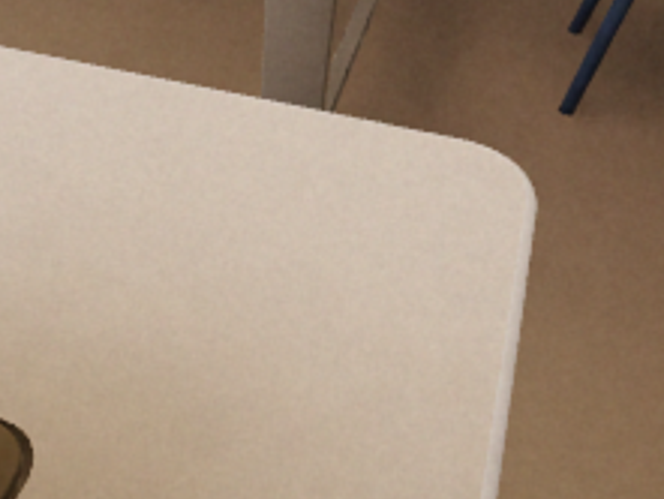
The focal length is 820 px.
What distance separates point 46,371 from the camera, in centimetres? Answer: 19.3 cm or so.
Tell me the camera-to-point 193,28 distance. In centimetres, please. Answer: Point 193,28 sits about 162.3 cm away.
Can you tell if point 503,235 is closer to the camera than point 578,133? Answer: Yes.
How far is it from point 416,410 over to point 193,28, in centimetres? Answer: Somewhere around 152.9 cm.
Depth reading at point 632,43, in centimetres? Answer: 170.2 cm, roughly.
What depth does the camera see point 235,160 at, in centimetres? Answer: The camera is 25.4 cm from point 235,160.
